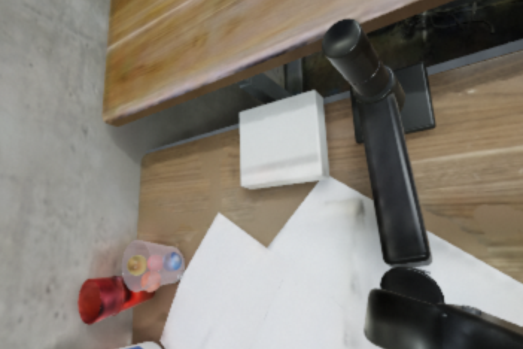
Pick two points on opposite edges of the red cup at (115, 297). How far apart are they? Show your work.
Real span ~ 6.6 cm
Edge pixels: (108, 277), (121, 311)
Apparent span = sqrt((121 - 108)**2 + (311 - 277)**2) = 36 px
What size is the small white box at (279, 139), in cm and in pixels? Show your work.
Real span ~ 14.4 cm
Edge pixels: (240, 143), (326, 135)
Apparent span = sqrt((326 - 240)**2 + (143 - 135)**2) = 86 px
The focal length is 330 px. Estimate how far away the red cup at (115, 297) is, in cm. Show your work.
Distance = focal length * real span / apparent span = 330 * 6.6 / 36 = 60.5 cm
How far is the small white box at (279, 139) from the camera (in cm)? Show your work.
Distance = focal length * real span / apparent span = 330 * 14.4 / 86 = 55.3 cm
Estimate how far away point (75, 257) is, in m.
0.621
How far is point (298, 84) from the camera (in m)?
1.398
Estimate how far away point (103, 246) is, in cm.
67.0
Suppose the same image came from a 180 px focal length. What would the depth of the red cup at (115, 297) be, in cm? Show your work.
Distance = focal length * real span / apparent span = 180 * 6.6 / 36 = 33.0 cm
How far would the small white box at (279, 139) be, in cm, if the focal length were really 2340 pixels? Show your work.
Distance = focal length * real span / apparent span = 2340 * 14.4 / 86 = 391.8 cm
